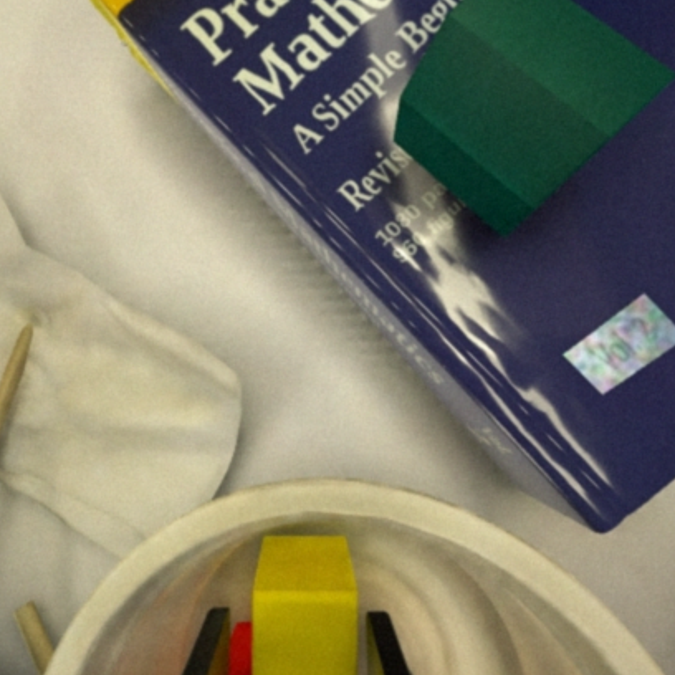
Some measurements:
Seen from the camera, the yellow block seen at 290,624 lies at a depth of 10 centimeters.
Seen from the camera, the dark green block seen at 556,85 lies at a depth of 7 centimeters.
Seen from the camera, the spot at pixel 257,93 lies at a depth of 11 centimeters.
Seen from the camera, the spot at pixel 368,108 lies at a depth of 11 centimeters.
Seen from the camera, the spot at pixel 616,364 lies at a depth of 10 centimeters.
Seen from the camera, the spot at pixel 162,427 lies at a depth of 13 centimeters.
